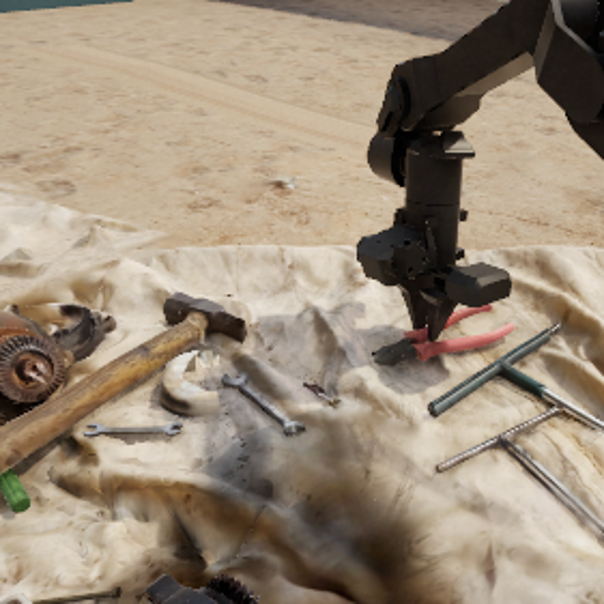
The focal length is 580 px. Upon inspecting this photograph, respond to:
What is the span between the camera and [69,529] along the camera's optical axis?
0.505 meters

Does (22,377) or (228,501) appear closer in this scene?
(228,501)

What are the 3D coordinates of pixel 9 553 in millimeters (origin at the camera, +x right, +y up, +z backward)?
(-215, -198, -490)

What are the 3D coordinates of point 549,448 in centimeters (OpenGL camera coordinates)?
(22.2, -13.2, -47.0)

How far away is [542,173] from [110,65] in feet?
4.506

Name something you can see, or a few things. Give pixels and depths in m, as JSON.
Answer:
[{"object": "hammer", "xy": [76, 403], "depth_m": 0.590}]

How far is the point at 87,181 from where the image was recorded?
1159 mm

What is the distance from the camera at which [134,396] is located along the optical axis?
0.629 metres

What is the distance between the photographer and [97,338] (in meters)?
0.721

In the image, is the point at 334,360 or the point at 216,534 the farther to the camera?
the point at 334,360

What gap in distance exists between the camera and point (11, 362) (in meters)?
0.586

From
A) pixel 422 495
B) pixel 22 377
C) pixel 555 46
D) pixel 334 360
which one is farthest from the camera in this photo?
pixel 334 360

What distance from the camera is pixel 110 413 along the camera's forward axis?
0.603 m

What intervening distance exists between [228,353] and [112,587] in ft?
0.953

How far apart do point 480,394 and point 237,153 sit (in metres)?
0.869

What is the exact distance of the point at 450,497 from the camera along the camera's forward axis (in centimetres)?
45.7

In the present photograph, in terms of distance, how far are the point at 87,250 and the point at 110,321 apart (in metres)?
0.215

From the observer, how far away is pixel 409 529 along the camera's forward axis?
43.9 cm
